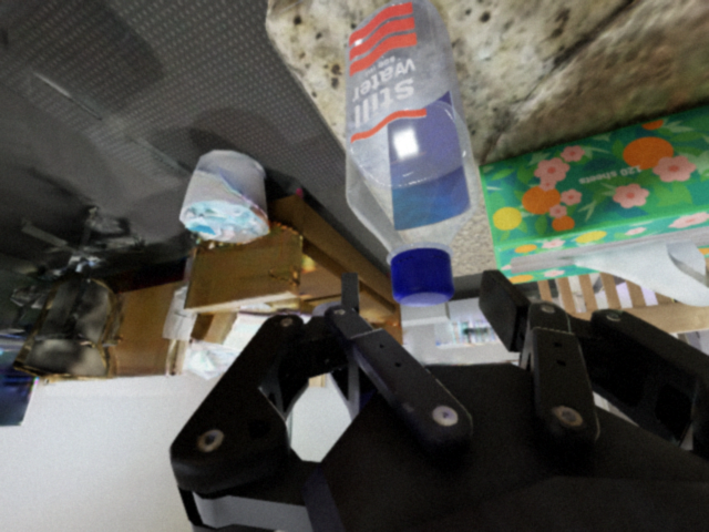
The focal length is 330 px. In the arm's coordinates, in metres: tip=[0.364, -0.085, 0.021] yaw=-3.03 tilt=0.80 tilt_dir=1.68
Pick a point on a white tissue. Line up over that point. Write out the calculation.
White tissue: pixel (640, 265)
Where the gripper would land: (415, 272)
Gap right in the picture ≈ 0.224 m
Gap up in the picture ≈ -0.113 m (as if seen from straight overhead; perspective puts the point's pixel above the landing spot)
Picture right, in the arm's axes = (cos(yaw), sin(yaw)) = (cos(-3.03), sin(-3.03)) = (-0.994, -0.111)
Picture up, in the arm's axes = (-sin(yaw), cos(yaw)) = (0.111, -0.994)
Move = gap right × picture right + gap up × picture up = 0.224 × (-0.994, -0.111) + (-0.113) × (0.111, -0.994) = (-0.235, 0.087) m
New position = tip + move = (0.364, -0.085) + (-0.235, 0.087) = (0.129, 0.002) m
Distance to move = √((-0.235)² + 0.087²) = 0.251 m
Already lined up (within 0.02 m)? 0.251 ≥ 0.02, so no
